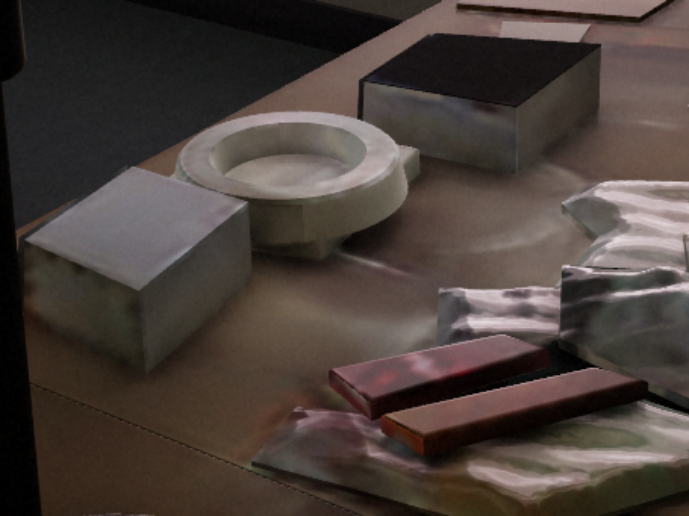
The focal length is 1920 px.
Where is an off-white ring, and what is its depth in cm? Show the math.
Pixel: (338, 183)
Edges: (175, 164), (405, 199)
Apparent size = √((405 - 175)² + (199 - 164)²) = 233 px
Real size ≈ 11.3 cm
Depth = focal length × real size / apparent size = 1920 × 11.3 / 233 = 93.1 cm
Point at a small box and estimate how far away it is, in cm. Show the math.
Pixel: (159, 242)
Edges: (54, 331), (213, 190)
Apparent size = √((213 - 54)² + (331 - 190)²) = 213 px
Real size ≈ 9.7 cm
Depth = focal length × real size / apparent size = 1920 × 9.7 / 213 = 87.4 cm
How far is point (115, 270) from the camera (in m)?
0.81
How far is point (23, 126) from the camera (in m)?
2.96
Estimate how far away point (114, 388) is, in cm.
80.4
